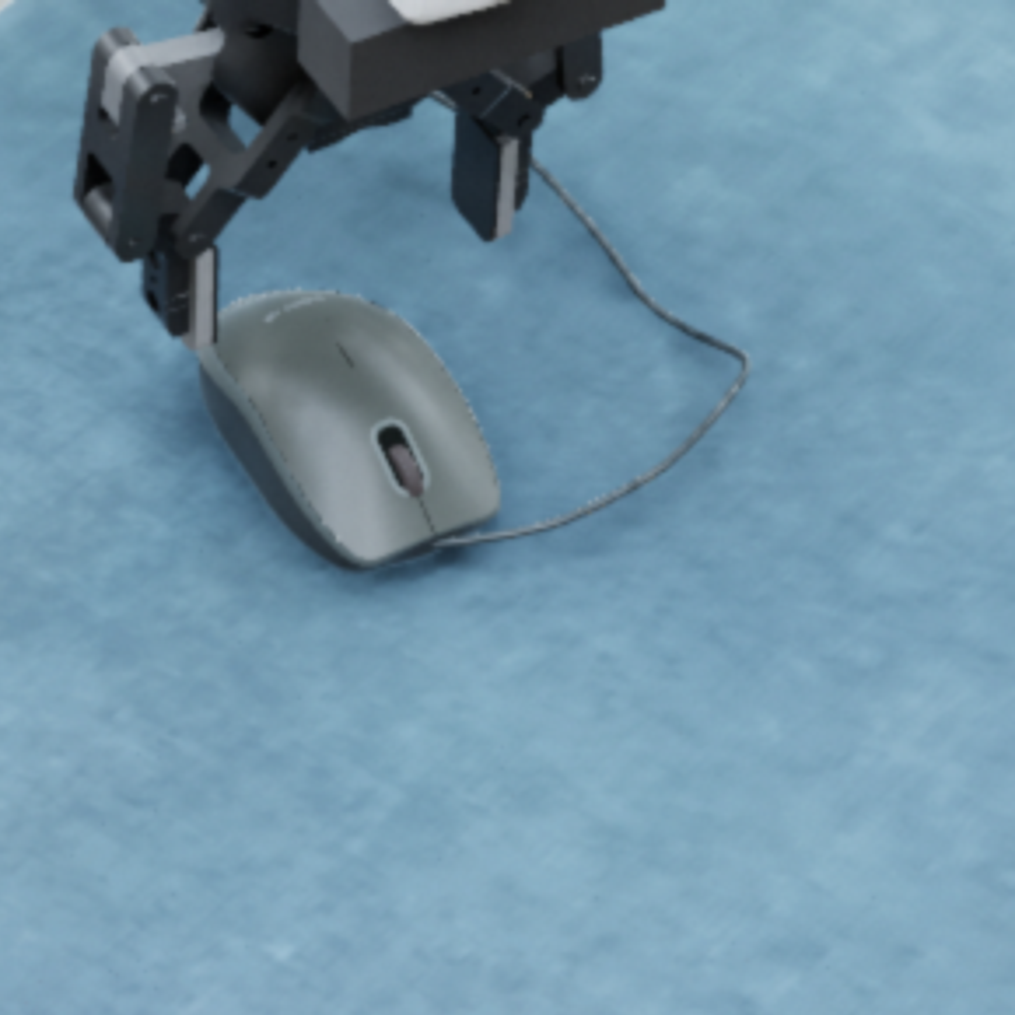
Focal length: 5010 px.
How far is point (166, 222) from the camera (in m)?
1.310
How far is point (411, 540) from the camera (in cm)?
137.4
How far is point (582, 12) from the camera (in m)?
1.223
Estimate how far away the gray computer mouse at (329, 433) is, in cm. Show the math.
True size ≈ 6.4 cm
Edge pixels: (252, 485), (440, 360)
Size in the image = √((440 − 252)² + (485 − 360)²) = 226 px
Distance from the camera = focal length × true size / size in the image = 5010 × 6.4 / 226 = 141.9 cm
